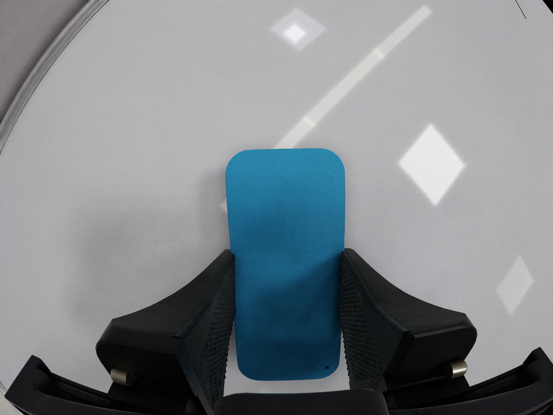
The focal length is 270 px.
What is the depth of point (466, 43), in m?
0.13
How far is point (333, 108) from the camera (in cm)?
13.9
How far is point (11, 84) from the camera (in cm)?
13.0
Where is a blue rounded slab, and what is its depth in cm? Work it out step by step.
Pixel: (300, 219)
Edges: (235, 264), (340, 264)
Span in the image = 340 - 235 = 105 px
True span: about 4.4 cm
Depth = focal length * true span / span in the image = 270 * 4.4 / 105 = 11.3 cm
